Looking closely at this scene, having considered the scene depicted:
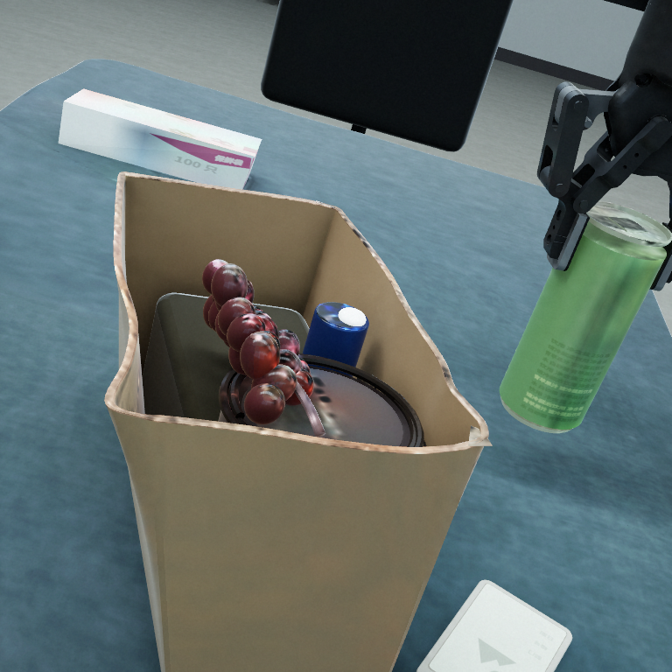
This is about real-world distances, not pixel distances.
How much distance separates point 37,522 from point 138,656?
0.099 m

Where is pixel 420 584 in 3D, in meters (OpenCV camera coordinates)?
(0.036, 0.106, 0.406)

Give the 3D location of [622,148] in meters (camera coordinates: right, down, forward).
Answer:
(0.160, -0.105, 0.533)

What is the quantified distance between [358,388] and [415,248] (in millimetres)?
531

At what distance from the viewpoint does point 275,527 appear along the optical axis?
1.210 feet

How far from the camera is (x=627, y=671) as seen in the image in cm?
51.3

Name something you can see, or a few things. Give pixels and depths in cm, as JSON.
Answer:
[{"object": "green drink can", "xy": [599, 311], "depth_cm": 56.5}]

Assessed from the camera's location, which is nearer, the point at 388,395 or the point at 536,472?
the point at 388,395

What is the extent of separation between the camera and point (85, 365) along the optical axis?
62.8cm

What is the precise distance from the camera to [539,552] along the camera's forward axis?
58.3 centimetres

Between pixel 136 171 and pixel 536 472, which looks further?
pixel 136 171

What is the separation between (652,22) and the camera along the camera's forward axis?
50.2 centimetres

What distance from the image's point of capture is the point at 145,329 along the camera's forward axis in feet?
1.859

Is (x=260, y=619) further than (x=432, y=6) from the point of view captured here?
No

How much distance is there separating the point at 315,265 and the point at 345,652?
235 millimetres

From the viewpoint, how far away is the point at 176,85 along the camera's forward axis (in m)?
1.227

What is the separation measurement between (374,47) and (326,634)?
5.317ft

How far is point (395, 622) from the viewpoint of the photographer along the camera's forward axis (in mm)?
417
